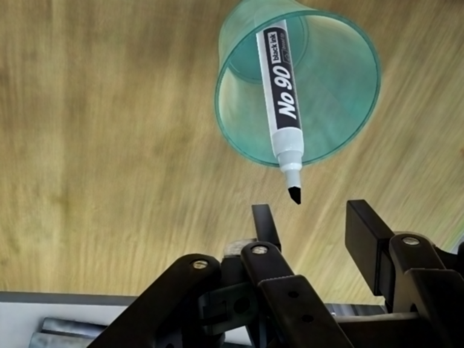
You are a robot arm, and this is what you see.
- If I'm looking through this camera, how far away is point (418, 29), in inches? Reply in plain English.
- The depth is 10.5 inches.
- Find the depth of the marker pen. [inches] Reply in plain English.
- It's 8.4 inches away.
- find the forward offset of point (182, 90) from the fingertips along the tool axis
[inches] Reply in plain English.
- 4.6 inches or so.
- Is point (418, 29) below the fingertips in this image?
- No.
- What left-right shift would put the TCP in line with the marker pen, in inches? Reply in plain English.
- From here, 0.3 inches to the left.
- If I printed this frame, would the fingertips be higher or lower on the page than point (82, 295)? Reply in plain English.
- The fingertips are higher in the frame.
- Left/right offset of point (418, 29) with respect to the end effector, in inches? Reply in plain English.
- Around 3.6 inches to the right.
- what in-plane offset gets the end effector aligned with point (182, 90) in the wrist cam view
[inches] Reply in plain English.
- 2.5 inches to the left and 1.6 inches up, roughly.
